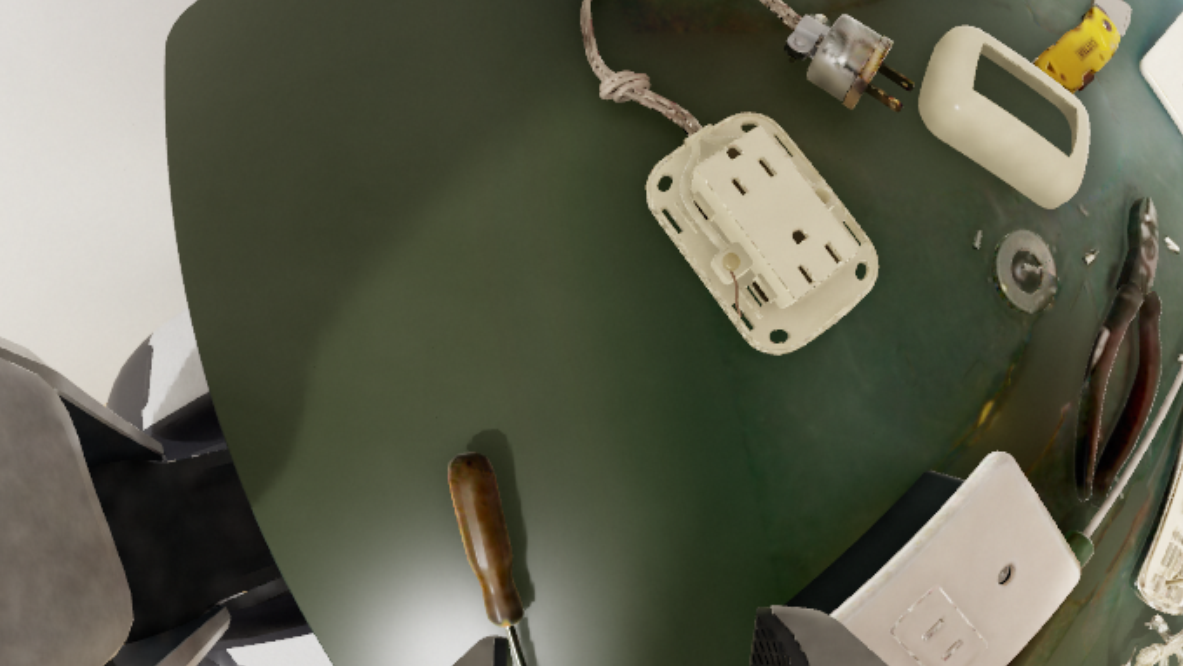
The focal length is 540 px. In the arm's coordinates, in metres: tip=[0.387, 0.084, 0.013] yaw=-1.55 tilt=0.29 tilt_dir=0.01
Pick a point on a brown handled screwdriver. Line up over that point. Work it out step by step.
Brown handled screwdriver: pixel (479, 476)
Going straight down, the gripper lands at: (638, 536)
Offset right in the image ≈ -0.056 m
Offset up in the image ≈ 0.024 m
Image right, in the arm's axes = (cos(yaw), sin(yaw)) = (cos(-1.55), sin(-1.55)) = (0.021, -1.000)
Image up, in the arm's axes = (-sin(yaw), cos(yaw)) = (1.000, 0.021)
Move = offset right × image right + offset up × image up = -0.056 × (0.021, -1.000) + 0.024 × (1.000, 0.021) = (0.023, 0.057) m
New position = tip + move = (0.387, 0.084) + (0.023, 0.057) = (0.410, 0.141) m
Distance to move = √(0.023² + 0.057²) = 0.061 m
Lined up to begin with (within 0.02 m)? 0.061 ≥ 0.02, so no
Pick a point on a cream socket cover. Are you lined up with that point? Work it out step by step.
Cream socket cover: pixel (952, 122)
Going straight down, the gripper lands at: (638, 536)
Offset right in the image ≈ 0.135 m
Offset up in the image ≈ 0.163 m
Image right, in the arm's axes = (cos(yaw), sin(yaw)) = (cos(-1.55), sin(-1.55)) = (0.021, -1.000)
Image up, in the arm's axes = (-sin(yaw), cos(yaw)) = (1.000, 0.021)
Move = offset right × image right + offset up × image up = 0.135 × (0.021, -1.000) + 0.163 × (1.000, 0.021) = (0.166, -0.132) m
New position = tip + move = (0.387, 0.084) + (0.166, -0.132) = (0.553, -0.048) m
Distance to move = √(0.166² + (-0.132)²) = 0.212 m
Lined up (within 0.02 m)? 0.212 ≥ 0.02, so no
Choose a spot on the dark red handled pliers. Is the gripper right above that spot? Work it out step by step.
Dark red handled pliers: pixel (1122, 311)
Going straight down, the gripper lands at: (638, 536)
Offset right in the image ≈ 0.230 m
Offset up in the image ≈ 0.078 m
Image right, in the arm's axes = (cos(yaw), sin(yaw)) = (cos(-1.55), sin(-1.55)) = (0.021, -1.000)
Image up, in the arm's axes = (-sin(yaw), cos(yaw)) = (1.000, 0.021)
Move = offset right × image right + offset up × image up = 0.230 × (0.021, -1.000) + 0.078 × (1.000, 0.021) = (0.083, -0.228) m
New position = tip + move = (0.387, 0.084) + (0.083, -0.228) = (0.470, -0.144) m
Distance to move = √(0.083² + (-0.228)²) = 0.243 m
Lined up (within 0.02 m)? 0.243 ≥ 0.02, so no
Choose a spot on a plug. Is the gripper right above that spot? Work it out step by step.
Plug: pixel (844, 63)
Going straight down, the gripper lands at: (638, 536)
Offset right in the image ≈ 0.080 m
Offset up in the image ≈ 0.176 m
Image right, in the arm's axes = (cos(yaw), sin(yaw)) = (cos(-1.55), sin(-1.55)) = (0.021, -1.000)
Image up, in the arm's axes = (-sin(yaw), cos(yaw)) = (1.000, 0.021)
Move = offset right × image right + offset up × image up = 0.080 × (0.021, -1.000) + 0.176 × (1.000, 0.021) = (0.178, -0.076) m
New position = tip + move = (0.387, 0.084) + (0.178, -0.076) = (0.565, 0.008) m
Distance to move = √(0.178² + (-0.076)²) = 0.194 m
Lined up (within 0.02 m)? 0.194 ≥ 0.02, so no
